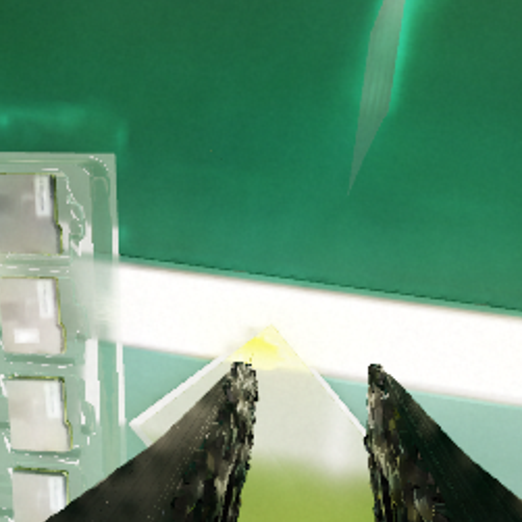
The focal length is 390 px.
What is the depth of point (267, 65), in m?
0.15
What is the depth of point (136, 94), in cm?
15.2
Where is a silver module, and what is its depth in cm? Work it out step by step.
Location: (40, 427)
Opposite edges: (8, 412), (66, 412)
Span in pixels = 66 - 8 = 58 px
Physical span ~ 2.4 cm
Depth = focal length * physical span / span in pixels = 390 * 2.4 / 58 = 16.1 cm
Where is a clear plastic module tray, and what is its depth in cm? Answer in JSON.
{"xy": [94, 331], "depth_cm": 15.2}
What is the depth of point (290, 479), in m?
0.16
